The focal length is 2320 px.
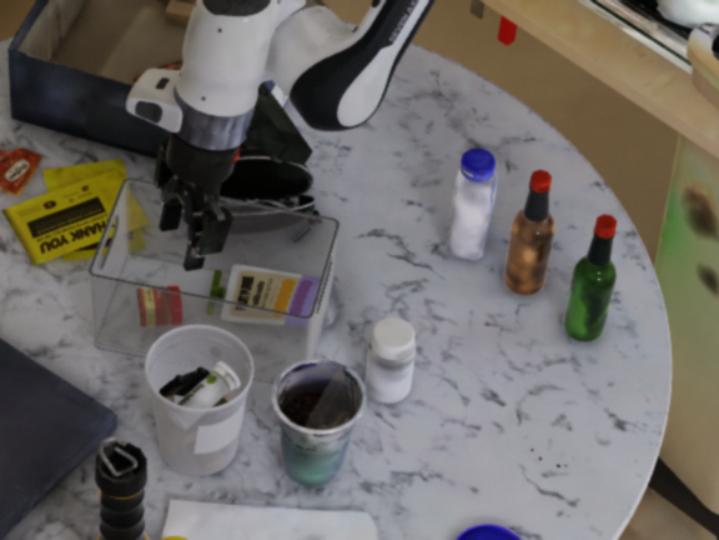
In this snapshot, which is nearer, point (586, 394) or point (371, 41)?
point (371, 41)

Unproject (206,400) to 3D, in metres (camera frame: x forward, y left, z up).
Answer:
(2.471, 0.163, -0.139)

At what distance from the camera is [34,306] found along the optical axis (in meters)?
2.663

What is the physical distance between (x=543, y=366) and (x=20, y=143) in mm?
701

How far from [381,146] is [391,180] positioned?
5.8 cm

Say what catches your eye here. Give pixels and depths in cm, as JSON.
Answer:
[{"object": "brown sauce bottle", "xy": [542, 225], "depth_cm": 264.3}, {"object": "green bottle", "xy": [593, 316], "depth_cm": 264.7}, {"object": "yellow pack", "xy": [49, 231], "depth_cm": 273.5}, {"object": "teal cup", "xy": [311, 441], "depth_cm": 243.8}, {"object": "white pill bottle", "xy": [385, 383], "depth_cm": 257.6}]

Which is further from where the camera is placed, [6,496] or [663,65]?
[663,65]

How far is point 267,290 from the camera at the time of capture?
2667mm

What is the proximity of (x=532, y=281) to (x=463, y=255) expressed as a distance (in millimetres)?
95

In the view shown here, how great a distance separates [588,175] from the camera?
285.9 centimetres

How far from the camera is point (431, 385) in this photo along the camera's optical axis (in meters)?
2.626

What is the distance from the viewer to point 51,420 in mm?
2529

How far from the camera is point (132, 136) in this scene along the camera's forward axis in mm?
2809

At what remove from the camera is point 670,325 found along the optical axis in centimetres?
318.6

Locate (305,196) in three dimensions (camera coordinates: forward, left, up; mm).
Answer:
(2777, 65, 87)

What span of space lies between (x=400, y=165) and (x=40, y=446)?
0.614 meters

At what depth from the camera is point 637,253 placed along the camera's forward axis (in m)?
2.780

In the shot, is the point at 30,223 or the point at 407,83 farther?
the point at 407,83
